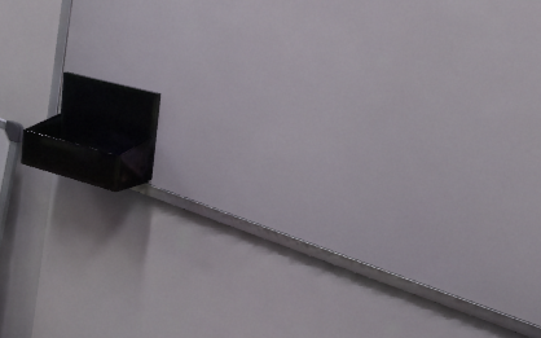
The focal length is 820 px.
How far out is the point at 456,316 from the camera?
4.268ft

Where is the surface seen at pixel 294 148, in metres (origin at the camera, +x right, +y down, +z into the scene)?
(0.037, -0.034, 1.336)

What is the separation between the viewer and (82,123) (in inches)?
58.06

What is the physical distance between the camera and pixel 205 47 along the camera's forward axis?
1.364 metres

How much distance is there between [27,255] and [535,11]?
1.054m

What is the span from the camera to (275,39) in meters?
1.312

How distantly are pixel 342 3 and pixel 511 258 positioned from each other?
45.3 centimetres

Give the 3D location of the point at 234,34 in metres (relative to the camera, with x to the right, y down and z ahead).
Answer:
(-0.060, -0.221, 1.337)

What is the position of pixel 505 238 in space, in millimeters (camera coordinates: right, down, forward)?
(340, 101, 1233)

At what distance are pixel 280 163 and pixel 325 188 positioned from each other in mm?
85

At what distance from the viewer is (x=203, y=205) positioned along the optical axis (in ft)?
4.659

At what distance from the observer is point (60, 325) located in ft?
5.359

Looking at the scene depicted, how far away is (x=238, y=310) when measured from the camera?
1.456 meters

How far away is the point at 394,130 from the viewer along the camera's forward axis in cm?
126.5

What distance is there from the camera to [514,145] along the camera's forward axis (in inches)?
47.27
